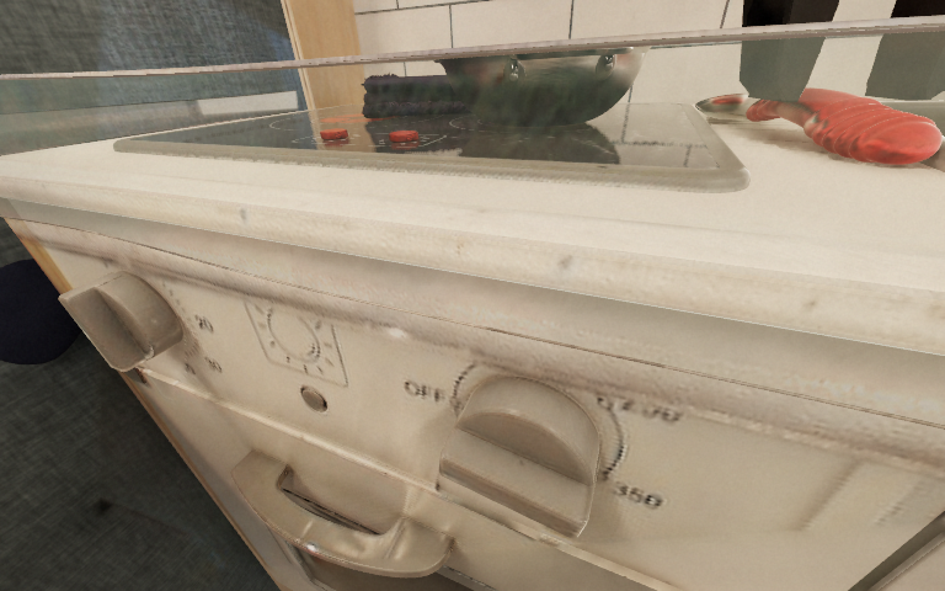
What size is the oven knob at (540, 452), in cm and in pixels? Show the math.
True span ≈ 3.8 cm
Endpoints: (459, 412), (596, 479)
Span in the image = √((596 − 459)² + (479 − 412)²) = 153 px
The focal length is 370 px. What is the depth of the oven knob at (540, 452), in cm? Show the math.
Depth = focal length × true span / span in the image = 370 × 3.8 / 153 = 9.2 cm
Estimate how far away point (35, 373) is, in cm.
26.9
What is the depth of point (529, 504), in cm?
9.0
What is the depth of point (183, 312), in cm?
16.1
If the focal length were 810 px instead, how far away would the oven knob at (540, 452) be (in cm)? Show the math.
Depth = focal length × true span / span in the image = 810 × 3.8 / 153 = 20.1 cm
